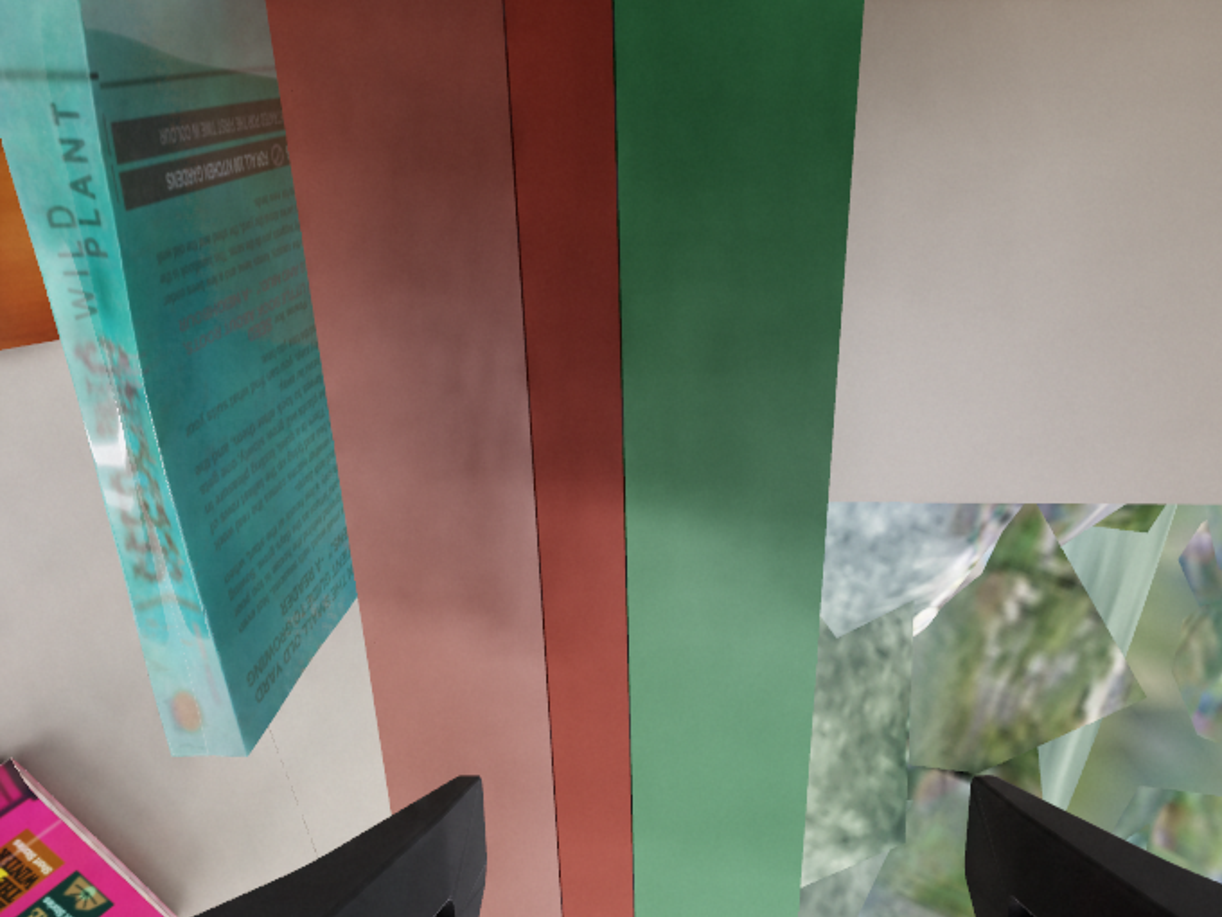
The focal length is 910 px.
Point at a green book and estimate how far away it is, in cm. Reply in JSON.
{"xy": [768, 191], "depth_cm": 10.9}
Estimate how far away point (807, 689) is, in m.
0.14
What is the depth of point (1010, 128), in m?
0.27
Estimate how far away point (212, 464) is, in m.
0.29
